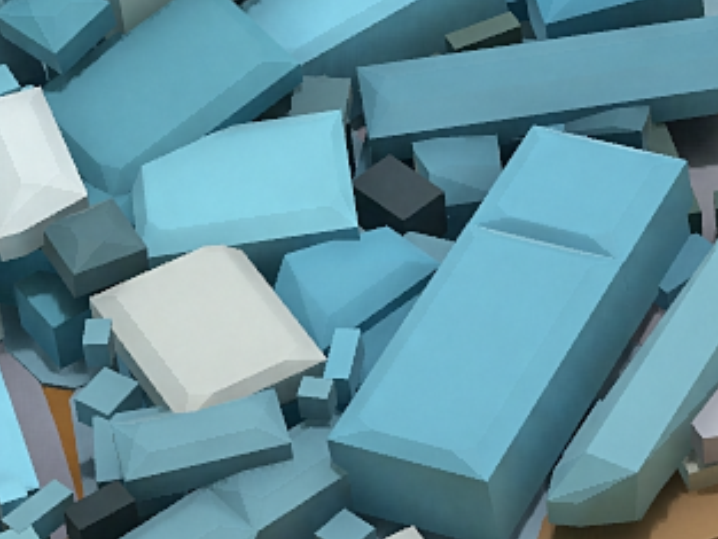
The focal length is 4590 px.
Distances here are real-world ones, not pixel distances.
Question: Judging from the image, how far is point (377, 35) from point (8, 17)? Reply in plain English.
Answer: Around 4 cm.

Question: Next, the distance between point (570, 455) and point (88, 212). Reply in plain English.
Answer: Straight line: 6 cm.

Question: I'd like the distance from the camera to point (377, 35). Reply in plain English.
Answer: 48 cm.

